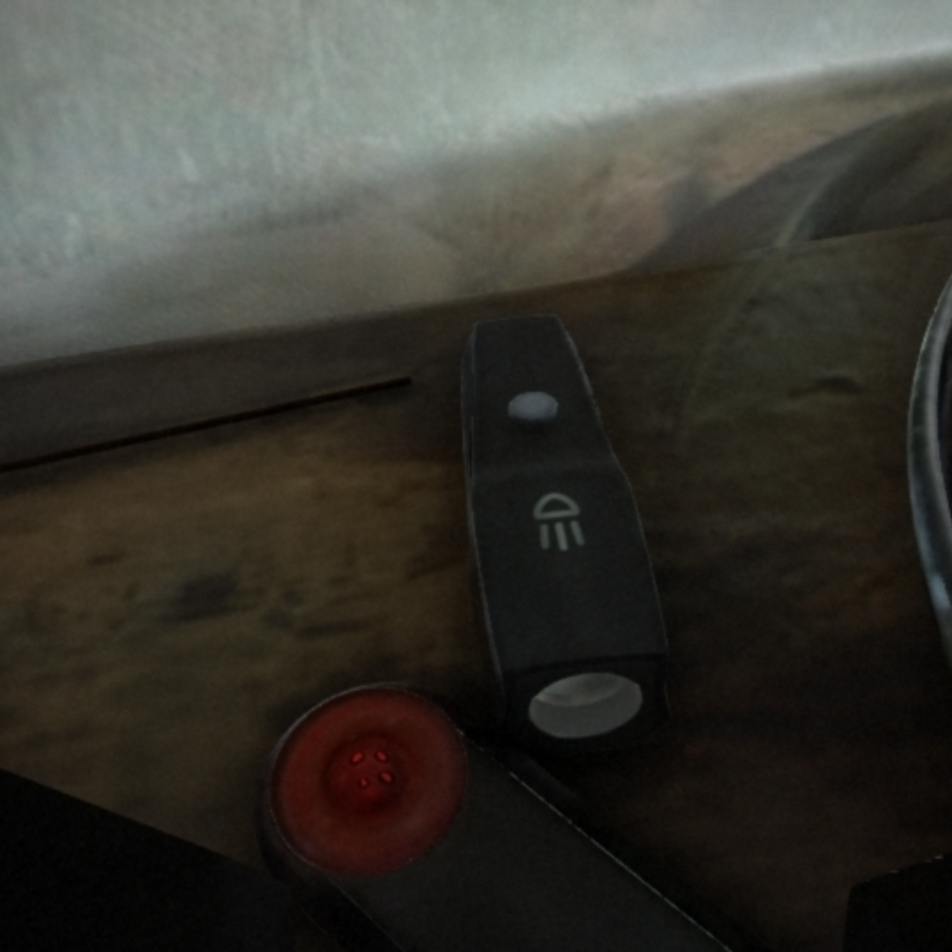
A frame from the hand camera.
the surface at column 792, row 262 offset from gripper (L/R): right: 7.4 centimeters
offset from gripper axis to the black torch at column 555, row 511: right: 0.2 centimeters and up: 1.3 centimeters
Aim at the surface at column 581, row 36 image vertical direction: up
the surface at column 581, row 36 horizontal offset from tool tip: right: 1.1 centimeters
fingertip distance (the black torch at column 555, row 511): 9.1 centimeters
